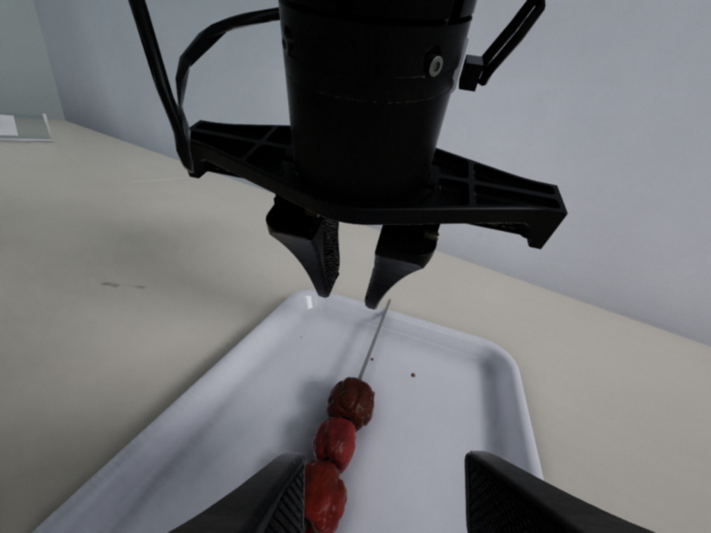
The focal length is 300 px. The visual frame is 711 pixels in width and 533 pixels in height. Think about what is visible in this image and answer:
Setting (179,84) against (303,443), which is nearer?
(179,84)

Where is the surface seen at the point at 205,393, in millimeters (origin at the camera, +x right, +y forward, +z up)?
(-86, 171, -73)

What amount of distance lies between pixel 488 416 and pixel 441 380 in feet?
0.119

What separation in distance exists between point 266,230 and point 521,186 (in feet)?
1.242

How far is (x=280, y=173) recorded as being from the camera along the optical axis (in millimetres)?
124

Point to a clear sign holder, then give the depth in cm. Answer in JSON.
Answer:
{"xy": [30, 128], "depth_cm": 77.0}

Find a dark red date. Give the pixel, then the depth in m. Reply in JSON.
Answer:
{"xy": [357, 402], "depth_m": 0.162}

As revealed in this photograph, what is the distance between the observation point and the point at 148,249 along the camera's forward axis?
0.344 m

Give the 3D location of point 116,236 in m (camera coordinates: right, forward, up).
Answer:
(-0.290, 0.363, 0.037)

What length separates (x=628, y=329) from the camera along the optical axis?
32.6 cm

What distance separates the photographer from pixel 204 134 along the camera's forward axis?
134mm

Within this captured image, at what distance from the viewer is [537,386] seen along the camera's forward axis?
0.231 meters

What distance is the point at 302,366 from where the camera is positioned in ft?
0.701

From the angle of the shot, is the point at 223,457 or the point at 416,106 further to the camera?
the point at 223,457

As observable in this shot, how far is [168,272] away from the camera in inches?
12.04

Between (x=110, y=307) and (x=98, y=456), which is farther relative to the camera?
(x=110, y=307)

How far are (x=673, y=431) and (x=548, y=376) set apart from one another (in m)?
0.079

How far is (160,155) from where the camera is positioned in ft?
2.763

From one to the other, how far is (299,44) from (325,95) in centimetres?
1.4
